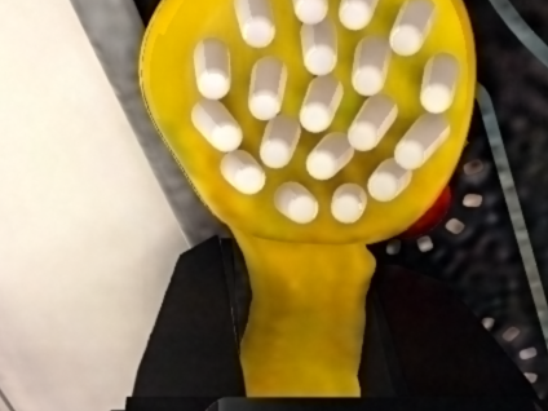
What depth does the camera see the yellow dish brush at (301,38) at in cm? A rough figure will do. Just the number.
12
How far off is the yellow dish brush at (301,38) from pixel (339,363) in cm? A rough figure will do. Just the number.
6
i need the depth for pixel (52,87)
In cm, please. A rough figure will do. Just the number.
15
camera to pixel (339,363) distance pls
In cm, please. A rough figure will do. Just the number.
16
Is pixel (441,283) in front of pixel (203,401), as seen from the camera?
No
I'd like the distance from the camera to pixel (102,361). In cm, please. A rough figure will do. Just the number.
17
